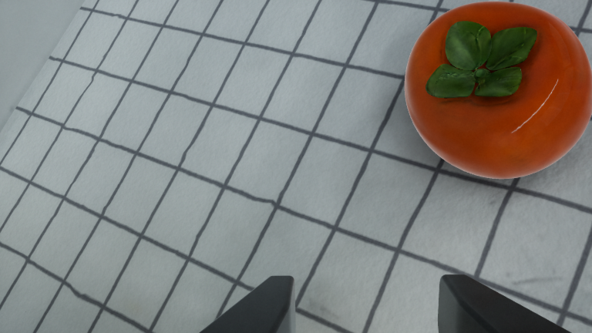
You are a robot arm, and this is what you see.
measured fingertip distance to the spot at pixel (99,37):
16.8 inches
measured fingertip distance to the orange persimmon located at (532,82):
7.2 inches
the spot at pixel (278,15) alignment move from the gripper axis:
1.4 inches left; 1.1 inches up
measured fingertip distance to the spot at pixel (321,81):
11.0 inches
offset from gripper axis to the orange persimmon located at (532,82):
3.2 inches right; 0.4 inches up
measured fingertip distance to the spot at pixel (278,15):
13.0 inches
